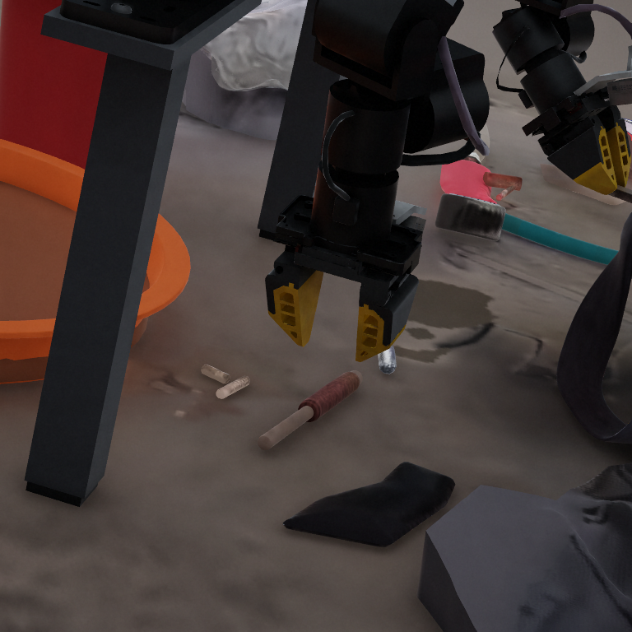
Find the depth of the teal hose at column 569, row 248.
Answer:
7.7 ft.
Along the viewing direction, how far away is the pink tyre inflator at column 464, row 186?
Answer:
7.9 ft.
For my depth test, please say which of the point at column 34, row 57 and the point at column 429, row 96 is the farther object.
Answer:
The point at column 34, row 57.
Work out how far the point at column 607, row 536 is from the camera's viewpoint.
Answer:
5.5 ft.
How far is the point at column 541, row 230 from where the picture was taken?
Answer:
7.8 ft.
